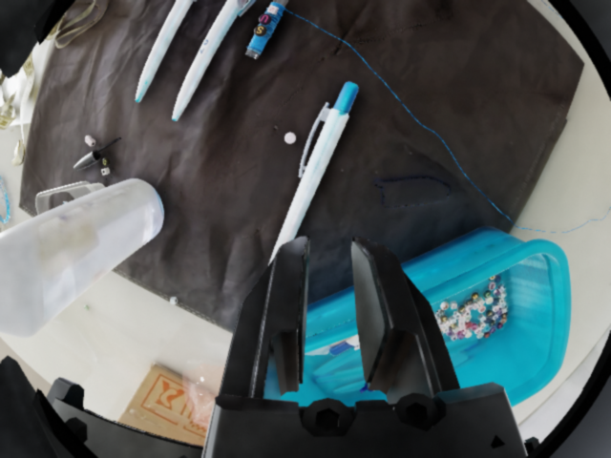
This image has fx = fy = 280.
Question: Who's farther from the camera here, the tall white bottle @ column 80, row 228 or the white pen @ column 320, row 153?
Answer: The white pen is more distant.

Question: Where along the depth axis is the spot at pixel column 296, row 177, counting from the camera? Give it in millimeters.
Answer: Approximately 175 millimeters.

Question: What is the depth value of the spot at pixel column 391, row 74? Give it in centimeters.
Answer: It's 14.6 centimeters away.

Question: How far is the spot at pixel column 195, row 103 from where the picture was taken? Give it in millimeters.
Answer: I'd estimate 162 millimeters.

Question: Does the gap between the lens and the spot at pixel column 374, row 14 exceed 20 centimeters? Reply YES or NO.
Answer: NO.

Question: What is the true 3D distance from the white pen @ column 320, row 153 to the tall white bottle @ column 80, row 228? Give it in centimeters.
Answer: roughly 13.5 centimeters

